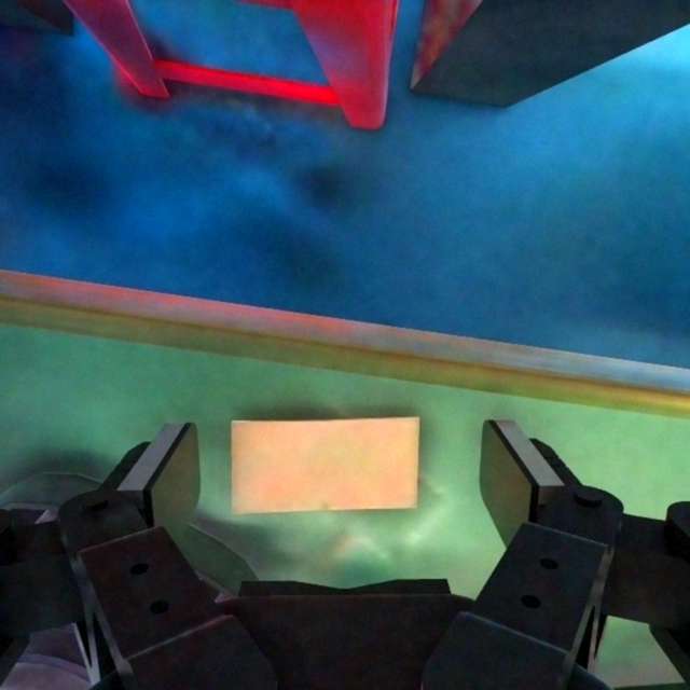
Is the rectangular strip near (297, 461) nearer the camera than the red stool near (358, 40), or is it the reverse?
The rectangular strip.
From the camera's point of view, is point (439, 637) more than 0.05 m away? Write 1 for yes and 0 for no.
1
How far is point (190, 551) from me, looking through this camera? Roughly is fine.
16 cm.
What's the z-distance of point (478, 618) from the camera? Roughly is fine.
7 cm.
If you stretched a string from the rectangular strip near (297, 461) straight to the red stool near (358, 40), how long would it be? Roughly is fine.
45 cm.
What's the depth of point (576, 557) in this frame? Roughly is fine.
8 cm.
